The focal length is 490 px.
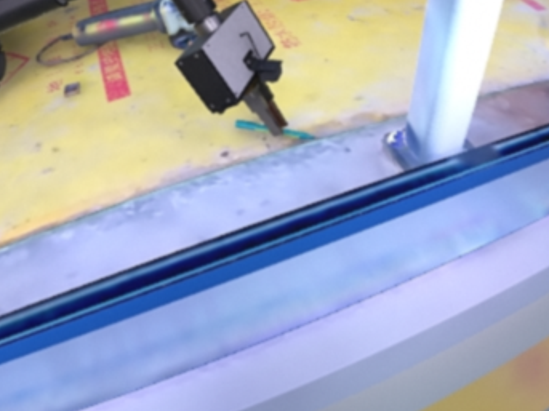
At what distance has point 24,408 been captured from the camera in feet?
1.125

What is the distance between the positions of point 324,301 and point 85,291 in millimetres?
200

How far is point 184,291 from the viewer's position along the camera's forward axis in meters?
0.399

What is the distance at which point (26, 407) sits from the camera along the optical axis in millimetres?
344

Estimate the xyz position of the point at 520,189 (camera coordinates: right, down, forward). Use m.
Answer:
(0.260, -0.019, 0.472)

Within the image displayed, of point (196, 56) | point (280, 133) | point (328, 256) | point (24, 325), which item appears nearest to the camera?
point (24, 325)

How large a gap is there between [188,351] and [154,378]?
0.035 m

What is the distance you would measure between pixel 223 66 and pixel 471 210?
12.83 inches

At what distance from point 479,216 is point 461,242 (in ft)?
0.132

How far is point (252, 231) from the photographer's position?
1.368 feet

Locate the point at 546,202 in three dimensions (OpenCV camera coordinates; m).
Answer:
(0.285, -0.005, 0.458)

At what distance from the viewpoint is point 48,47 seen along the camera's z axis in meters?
0.918

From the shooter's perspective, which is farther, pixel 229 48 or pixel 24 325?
pixel 229 48

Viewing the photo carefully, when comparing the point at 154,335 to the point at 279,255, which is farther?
the point at 279,255

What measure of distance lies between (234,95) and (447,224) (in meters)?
0.291

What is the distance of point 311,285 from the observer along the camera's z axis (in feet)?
1.346

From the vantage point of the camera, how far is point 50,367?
368 mm

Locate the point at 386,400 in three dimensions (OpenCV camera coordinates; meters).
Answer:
(0.133, 0.237, 0.548)

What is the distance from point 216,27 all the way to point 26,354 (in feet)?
1.386

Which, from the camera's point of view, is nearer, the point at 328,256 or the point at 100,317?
the point at 100,317

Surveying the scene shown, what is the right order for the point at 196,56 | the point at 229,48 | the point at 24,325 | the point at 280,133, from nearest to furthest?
the point at 24,325 < the point at 196,56 < the point at 229,48 < the point at 280,133

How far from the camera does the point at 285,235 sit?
16.08 inches

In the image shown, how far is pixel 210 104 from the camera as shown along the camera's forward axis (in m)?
0.591
